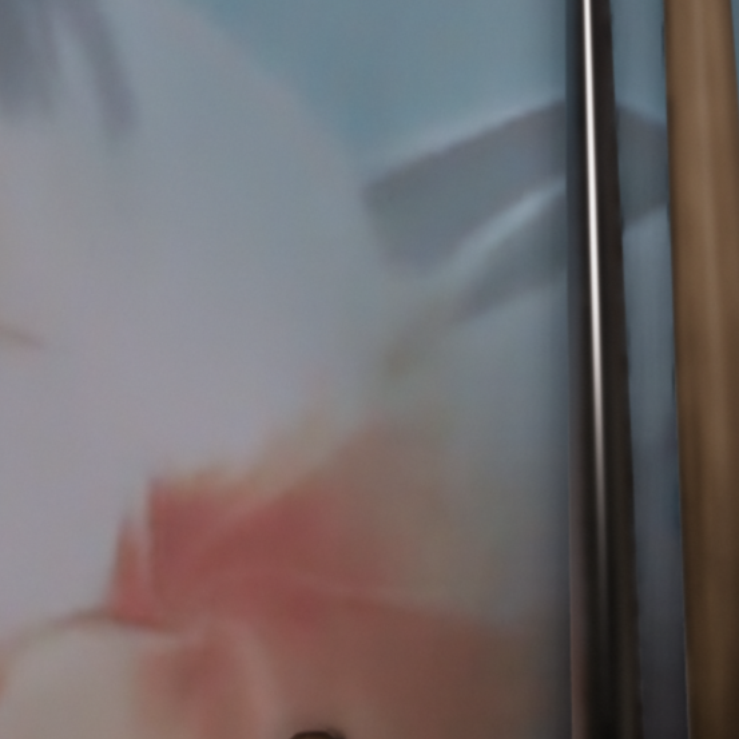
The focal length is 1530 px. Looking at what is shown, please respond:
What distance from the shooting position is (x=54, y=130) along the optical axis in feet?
0.41

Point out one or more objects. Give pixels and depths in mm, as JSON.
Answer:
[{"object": "steel chopstick", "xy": [615, 702], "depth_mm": 121}]

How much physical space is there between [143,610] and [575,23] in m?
0.06

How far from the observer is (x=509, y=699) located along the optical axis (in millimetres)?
127

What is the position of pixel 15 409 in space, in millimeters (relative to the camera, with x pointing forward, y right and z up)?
(126, -29, -3)

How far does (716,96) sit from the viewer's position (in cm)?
11.8

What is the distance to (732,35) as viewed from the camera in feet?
0.39

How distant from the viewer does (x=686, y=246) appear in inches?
4.71

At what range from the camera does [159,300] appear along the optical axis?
12.6 cm

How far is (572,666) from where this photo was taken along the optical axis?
123 millimetres

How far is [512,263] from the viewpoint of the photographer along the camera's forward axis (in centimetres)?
12.6

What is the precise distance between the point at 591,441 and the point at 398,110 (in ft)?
0.10

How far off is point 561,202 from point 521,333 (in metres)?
0.01

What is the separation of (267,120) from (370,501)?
3.3 centimetres

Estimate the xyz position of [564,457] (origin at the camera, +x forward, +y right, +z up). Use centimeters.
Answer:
(12.6, 1.6, -0.7)
